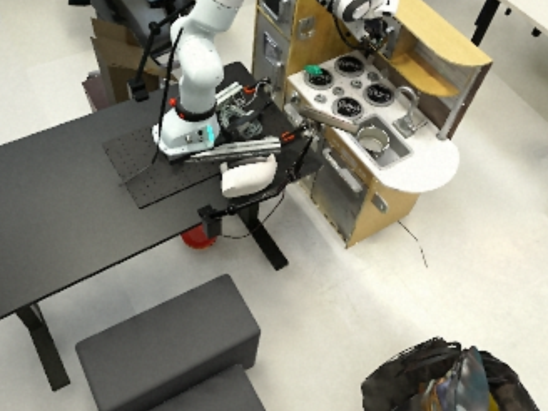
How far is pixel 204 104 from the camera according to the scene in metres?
1.66

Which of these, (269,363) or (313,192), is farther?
(313,192)

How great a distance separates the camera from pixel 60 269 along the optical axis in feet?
5.16

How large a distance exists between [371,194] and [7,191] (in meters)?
1.32

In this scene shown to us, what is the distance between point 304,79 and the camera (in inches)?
90.25

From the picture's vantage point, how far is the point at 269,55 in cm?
240.6

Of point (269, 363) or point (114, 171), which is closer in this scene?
point (114, 171)

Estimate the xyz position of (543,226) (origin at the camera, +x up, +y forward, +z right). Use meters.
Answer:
(-0.104, 2.689, 1.348)

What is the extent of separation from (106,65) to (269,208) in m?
0.98

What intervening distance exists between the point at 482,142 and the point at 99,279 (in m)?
2.12

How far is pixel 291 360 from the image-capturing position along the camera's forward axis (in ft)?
7.23

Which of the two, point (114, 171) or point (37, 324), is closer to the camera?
point (114, 171)

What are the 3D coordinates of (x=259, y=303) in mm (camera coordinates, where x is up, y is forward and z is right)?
(-423, 2328, -61)

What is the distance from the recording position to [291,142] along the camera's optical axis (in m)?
1.92

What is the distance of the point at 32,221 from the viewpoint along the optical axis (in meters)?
1.65

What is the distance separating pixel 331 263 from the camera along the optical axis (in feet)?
8.10

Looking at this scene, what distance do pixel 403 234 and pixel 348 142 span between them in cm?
68.6

